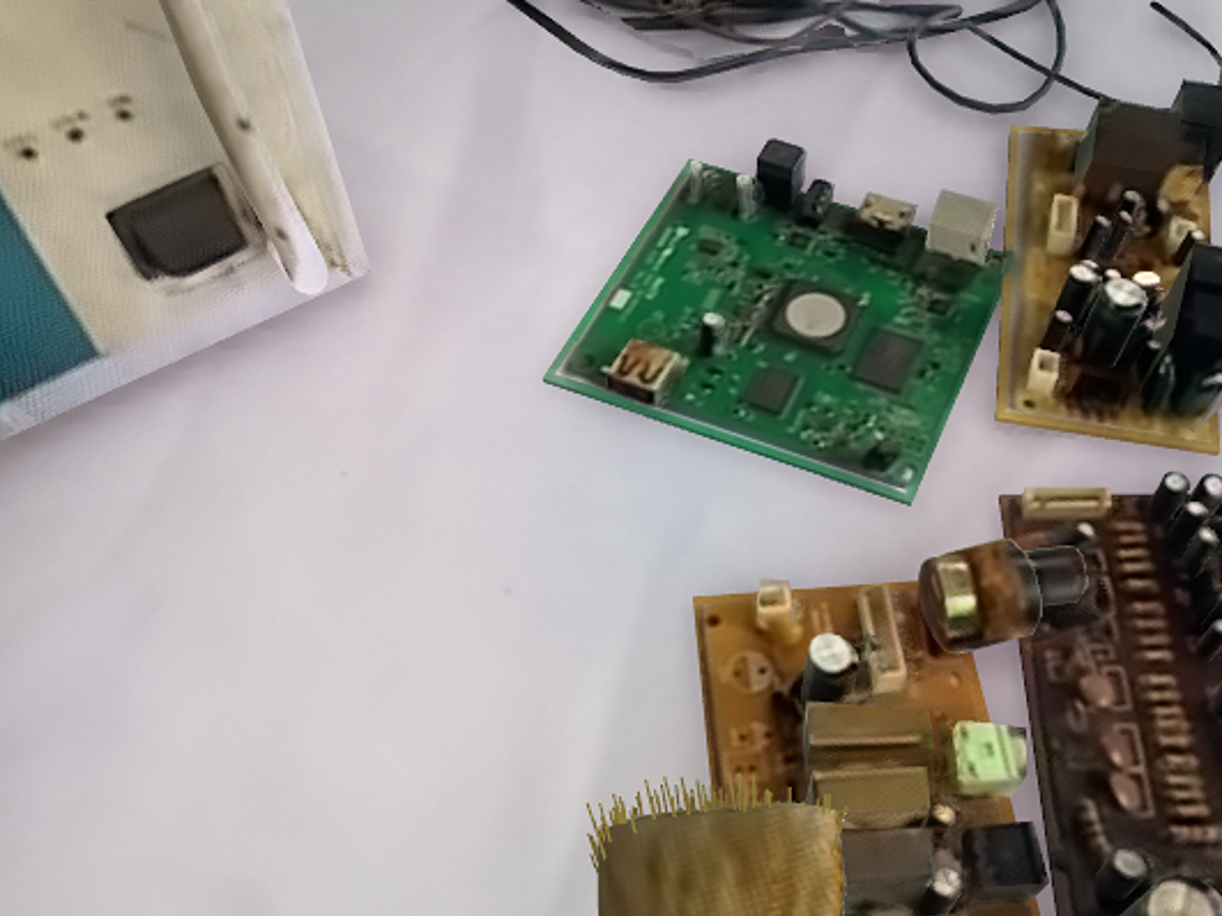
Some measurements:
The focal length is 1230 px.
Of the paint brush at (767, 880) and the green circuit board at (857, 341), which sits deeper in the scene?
The green circuit board.
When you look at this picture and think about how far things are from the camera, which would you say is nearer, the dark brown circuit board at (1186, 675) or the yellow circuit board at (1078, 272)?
The dark brown circuit board.
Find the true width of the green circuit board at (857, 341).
100 mm.
